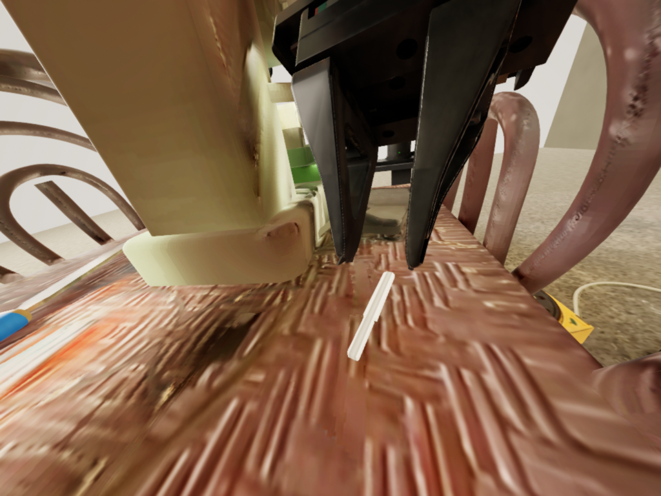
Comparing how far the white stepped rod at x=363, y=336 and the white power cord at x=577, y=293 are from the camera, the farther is the white power cord.
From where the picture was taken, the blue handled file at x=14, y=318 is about 13.5 cm away.
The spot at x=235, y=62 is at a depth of 12.2 cm.
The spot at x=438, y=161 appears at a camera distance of 6.0 cm.
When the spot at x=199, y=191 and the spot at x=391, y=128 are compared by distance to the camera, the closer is the spot at x=391, y=128.
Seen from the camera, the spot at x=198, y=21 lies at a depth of 9.4 cm.
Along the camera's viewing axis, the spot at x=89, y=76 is 10.7 cm out.
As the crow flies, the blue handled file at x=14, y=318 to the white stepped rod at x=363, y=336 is 24.3 cm.
